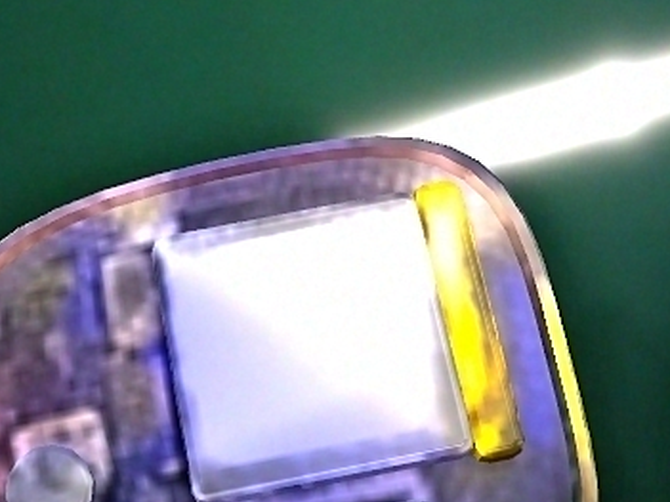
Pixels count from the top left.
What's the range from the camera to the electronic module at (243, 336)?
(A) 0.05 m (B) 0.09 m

(B) 0.09 m

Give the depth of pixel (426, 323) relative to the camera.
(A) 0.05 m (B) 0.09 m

(B) 0.09 m

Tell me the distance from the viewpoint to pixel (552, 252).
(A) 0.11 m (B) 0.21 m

(A) 0.11 m

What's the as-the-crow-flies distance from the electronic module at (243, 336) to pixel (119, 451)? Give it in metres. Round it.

0.01 m

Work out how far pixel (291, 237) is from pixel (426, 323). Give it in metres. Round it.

0.01 m

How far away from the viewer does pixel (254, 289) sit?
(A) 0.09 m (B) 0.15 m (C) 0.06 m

(A) 0.09 m

